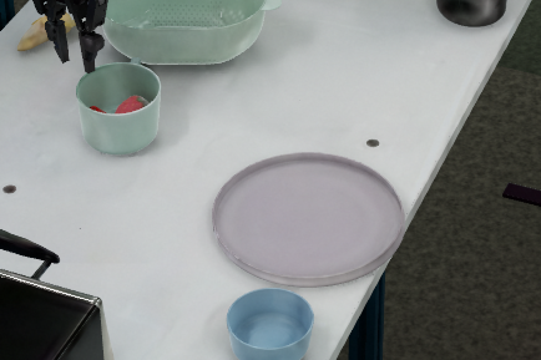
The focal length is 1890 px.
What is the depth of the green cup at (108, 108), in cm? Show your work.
Real size ~ 11.7 cm
Edge pixels: (80, 114), (160, 100)
Apparent size = sqrt((160 - 80)**2 + (114 - 100)**2) = 81 px
Depth = focal length * real size / apparent size = 1890 * 11.7 / 81 = 273.0 cm
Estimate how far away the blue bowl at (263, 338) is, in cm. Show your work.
Real size ~ 11.2 cm
Edge pixels: (226, 323), (313, 323)
Apparent size = 313 - 226 = 87 px
Depth = focal length * real size / apparent size = 1890 * 11.2 / 87 = 243.3 cm
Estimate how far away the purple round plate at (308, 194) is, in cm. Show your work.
Real size ~ 27.1 cm
Edge pixels: (211, 219), (405, 219)
Apparent size = 405 - 211 = 194 px
Depth = focal length * real size / apparent size = 1890 * 27.1 / 194 = 264.0 cm
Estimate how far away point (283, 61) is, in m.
2.946
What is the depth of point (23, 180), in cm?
270.3
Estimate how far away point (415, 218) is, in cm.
376.8
